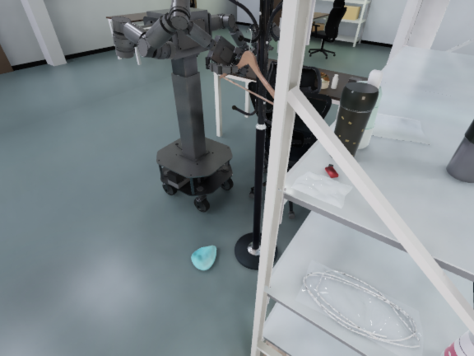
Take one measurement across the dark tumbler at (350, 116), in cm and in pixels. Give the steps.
True size ≈ 7.6 cm
Edge pixels: (338, 111), (367, 123)
Size in the image = √((367 − 338)² + (123 − 111)²) = 31 px
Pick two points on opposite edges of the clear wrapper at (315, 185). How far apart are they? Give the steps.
True size ≈ 11.8 cm
Edge pixels: (297, 178), (344, 196)
Size in the image = √((344 − 297)² + (196 − 178)²) = 50 px
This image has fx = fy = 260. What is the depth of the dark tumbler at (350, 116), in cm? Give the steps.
Depth = focal length × true size ÷ size in the image = 260 × 7.6 ÷ 31 = 63.7 cm
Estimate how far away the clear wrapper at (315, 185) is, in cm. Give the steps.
Depth = focal length × true size ÷ size in the image = 260 × 11.8 ÷ 50 = 61.4 cm
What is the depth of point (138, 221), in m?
2.081
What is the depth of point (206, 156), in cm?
210.5
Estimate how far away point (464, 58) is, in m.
1.670
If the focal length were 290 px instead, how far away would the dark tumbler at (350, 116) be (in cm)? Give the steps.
Depth = focal length × true size ÷ size in the image = 290 × 7.6 ÷ 31 = 71.1 cm
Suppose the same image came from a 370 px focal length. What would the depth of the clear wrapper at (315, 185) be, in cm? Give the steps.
Depth = focal length × true size ÷ size in the image = 370 × 11.8 ÷ 50 = 87.3 cm
